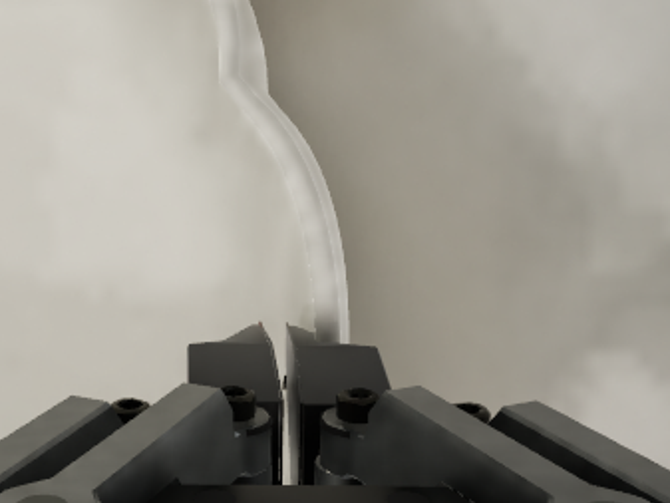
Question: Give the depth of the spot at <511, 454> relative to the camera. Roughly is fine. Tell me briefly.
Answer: I'd say 14 cm.

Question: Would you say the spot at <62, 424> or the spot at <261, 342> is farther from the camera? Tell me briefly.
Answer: Probably the spot at <261, 342>.

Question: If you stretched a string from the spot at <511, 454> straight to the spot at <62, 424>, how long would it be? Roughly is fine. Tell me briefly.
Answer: I'd say 5 cm.

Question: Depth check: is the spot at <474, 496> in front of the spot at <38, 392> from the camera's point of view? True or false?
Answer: true

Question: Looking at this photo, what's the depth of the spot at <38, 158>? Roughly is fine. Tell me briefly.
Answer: Its depth is about 28 cm.

